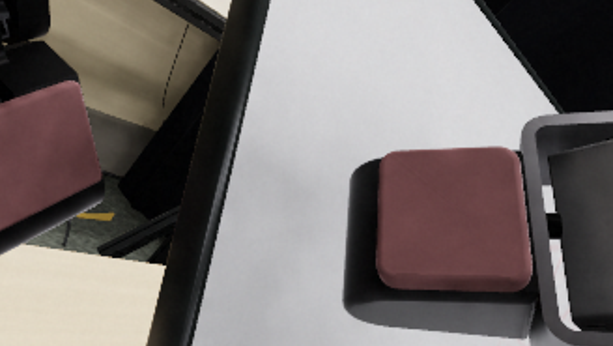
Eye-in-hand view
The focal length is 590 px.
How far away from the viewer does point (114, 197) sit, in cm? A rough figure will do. 190 centimeters.
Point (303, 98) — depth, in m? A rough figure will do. 0.11 meters.
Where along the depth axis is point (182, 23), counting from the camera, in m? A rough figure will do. 1.71 meters.
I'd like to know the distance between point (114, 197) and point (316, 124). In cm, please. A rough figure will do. 189 centimeters.
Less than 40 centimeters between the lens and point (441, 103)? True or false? True.
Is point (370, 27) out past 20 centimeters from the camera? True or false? False.
